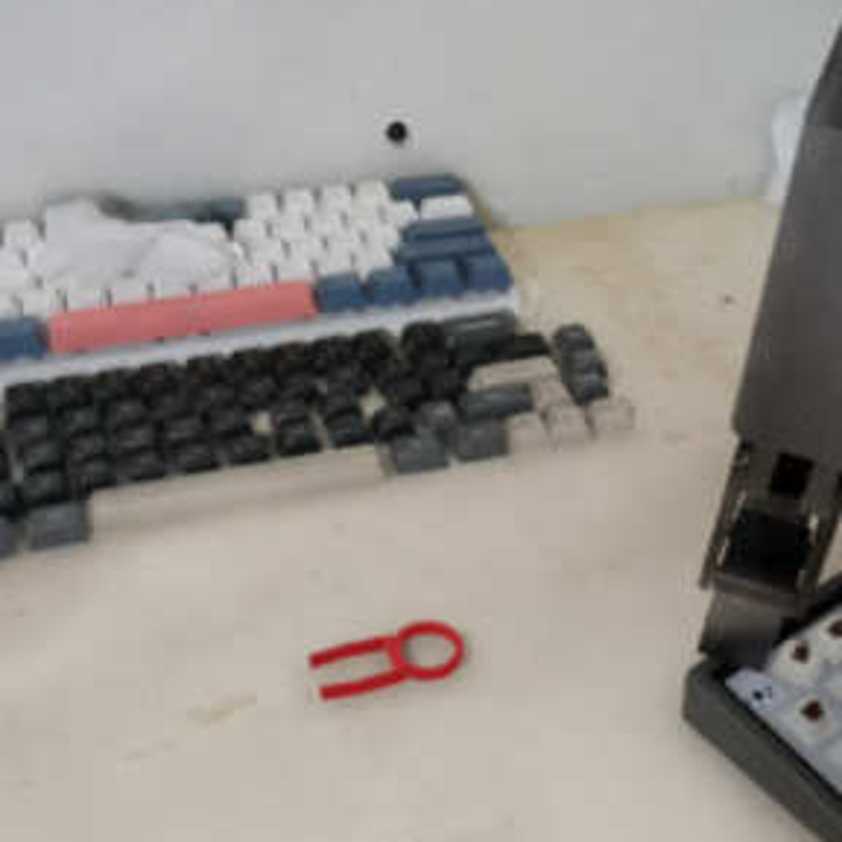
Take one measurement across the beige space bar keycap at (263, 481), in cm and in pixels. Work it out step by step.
Actual size: about 11.6 cm
Opposite edges: (88, 512), (379, 462)
Size in the image = sqrt((379 - 88)^2 + (512 - 462)^2) = 295 px
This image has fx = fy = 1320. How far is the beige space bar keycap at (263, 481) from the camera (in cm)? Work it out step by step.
Distance from the camera = focal length * actual size / size in the image = 1320 * 11.6 / 295 = 51.9 cm
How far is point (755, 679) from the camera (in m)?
0.456
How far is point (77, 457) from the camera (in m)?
0.543
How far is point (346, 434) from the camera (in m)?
0.565
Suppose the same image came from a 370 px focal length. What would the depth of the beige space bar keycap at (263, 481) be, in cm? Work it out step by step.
Distance from the camera = focal length * actual size / size in the image = 370 * 11.6 / 295 = 14.5 cm
